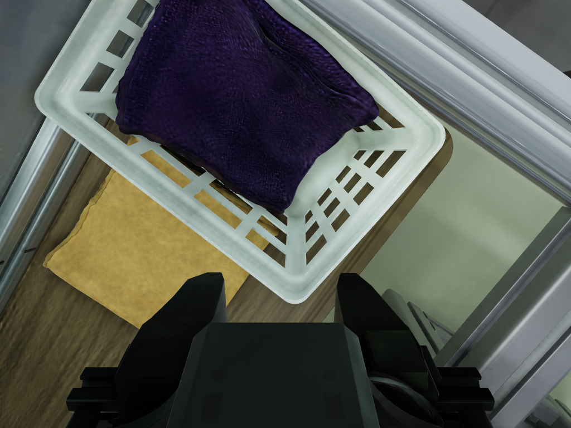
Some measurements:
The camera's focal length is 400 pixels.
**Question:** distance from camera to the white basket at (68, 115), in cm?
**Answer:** Approximately 18 cm

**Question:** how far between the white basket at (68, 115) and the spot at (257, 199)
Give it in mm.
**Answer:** Approximately 97 mm

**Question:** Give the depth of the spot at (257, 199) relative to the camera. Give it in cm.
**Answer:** Approximately 22 cm

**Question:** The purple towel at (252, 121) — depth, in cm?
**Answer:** Approximately 20 cm

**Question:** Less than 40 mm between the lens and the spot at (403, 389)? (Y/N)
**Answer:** N

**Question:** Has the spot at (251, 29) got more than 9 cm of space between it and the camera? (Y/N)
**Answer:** Y

